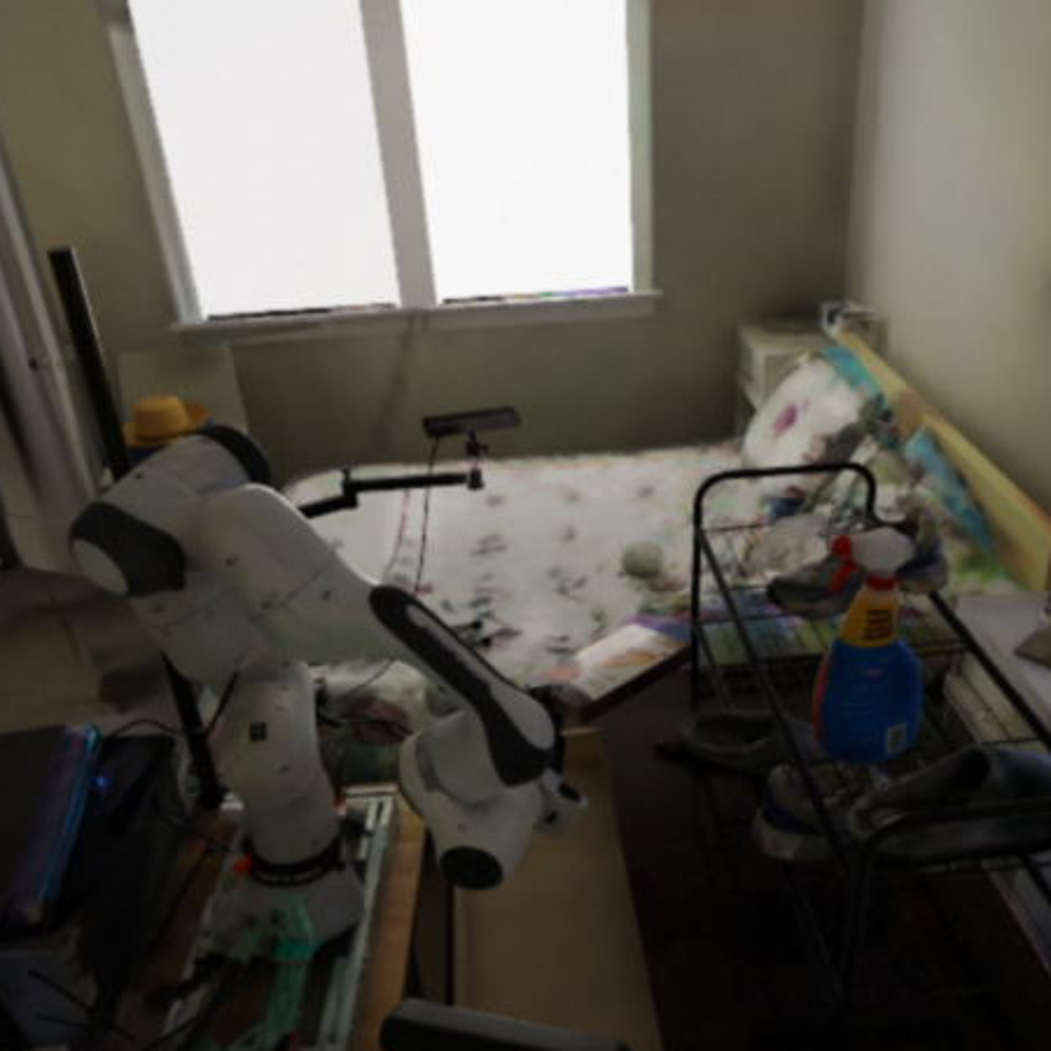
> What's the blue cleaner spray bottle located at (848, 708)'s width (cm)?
About 10.6cm
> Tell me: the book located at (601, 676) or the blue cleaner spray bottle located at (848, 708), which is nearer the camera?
The blue cleaner spray bottle
